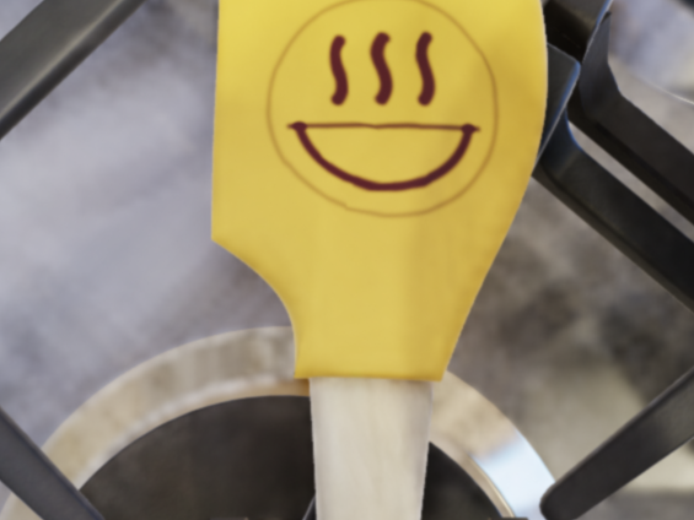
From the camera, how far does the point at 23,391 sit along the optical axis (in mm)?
239

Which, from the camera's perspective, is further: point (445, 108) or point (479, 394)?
point (479, 394)

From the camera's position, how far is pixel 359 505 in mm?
153

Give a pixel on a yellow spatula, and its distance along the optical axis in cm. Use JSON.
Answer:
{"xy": [342, 218], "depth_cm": 16.4}

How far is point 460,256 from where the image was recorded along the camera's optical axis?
0.162 meters

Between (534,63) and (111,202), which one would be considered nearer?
(534,63)

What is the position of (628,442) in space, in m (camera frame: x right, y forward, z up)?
(0.051, 0.166, -0.033)

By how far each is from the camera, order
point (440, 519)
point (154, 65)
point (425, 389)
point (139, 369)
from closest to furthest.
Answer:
1. point (425, 389)
2. point (440, 519)
3. point (139, 369)
4. point (154, 65)

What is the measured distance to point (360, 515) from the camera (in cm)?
15.2

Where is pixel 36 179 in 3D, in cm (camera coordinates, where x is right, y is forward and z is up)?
(-8.5, 25.4, 2.2)

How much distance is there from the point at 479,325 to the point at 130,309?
0.307 ft

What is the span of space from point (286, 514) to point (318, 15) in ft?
0.336

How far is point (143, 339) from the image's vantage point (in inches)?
9.59

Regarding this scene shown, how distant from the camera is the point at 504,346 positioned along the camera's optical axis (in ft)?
0.807

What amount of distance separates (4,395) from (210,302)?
59 millimetres

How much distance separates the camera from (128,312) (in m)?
0.245

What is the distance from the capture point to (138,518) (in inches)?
7.62

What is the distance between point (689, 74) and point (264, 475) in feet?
0.538
